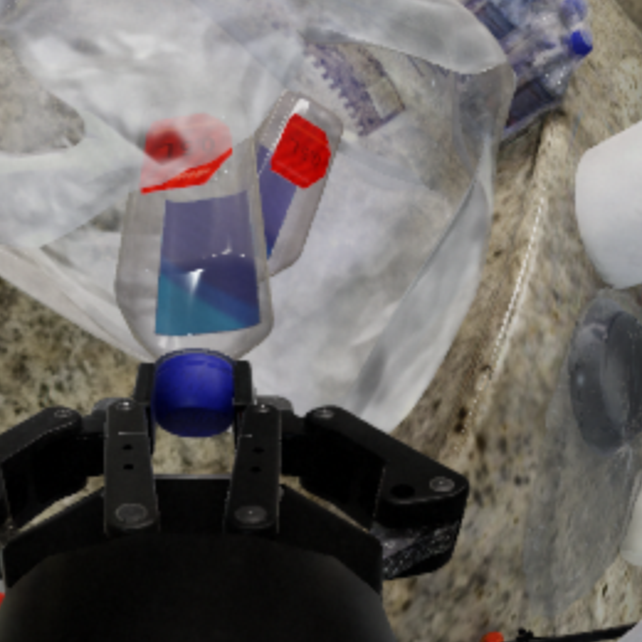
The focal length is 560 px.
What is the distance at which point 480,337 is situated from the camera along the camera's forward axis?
1.509ft

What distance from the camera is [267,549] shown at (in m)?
0.085

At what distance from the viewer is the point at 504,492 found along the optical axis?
0.401m

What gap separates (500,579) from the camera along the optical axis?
0.390 meters

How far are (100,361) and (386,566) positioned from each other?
29.5 centimetres

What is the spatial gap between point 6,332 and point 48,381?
0.044 metres

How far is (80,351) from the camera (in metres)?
0.362

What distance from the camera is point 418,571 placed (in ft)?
0.457

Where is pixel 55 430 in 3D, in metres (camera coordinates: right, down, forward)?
(-0.072, 0.035, 0.147)

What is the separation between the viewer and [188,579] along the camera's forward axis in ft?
0.245

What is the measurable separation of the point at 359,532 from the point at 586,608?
466 mm

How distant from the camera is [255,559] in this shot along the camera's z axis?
3.20 inches

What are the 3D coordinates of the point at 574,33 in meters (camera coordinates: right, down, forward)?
(0.272, -0.263, 0.480)

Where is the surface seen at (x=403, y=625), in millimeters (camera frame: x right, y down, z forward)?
(62, 205, 339)

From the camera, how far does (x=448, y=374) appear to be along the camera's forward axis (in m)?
0.465
